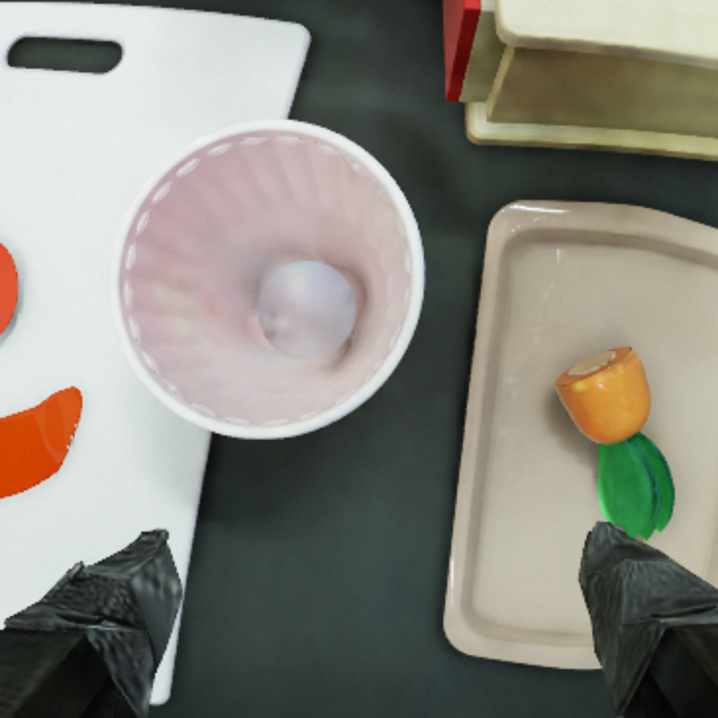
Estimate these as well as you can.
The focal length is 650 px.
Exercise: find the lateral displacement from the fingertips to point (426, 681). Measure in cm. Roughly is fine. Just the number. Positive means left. -2
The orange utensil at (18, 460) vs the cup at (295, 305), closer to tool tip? cup
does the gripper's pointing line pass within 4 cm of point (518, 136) nope
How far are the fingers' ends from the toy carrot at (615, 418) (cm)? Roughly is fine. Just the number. 19
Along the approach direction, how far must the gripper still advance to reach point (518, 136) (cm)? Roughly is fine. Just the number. 23
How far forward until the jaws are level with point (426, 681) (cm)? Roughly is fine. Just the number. 9
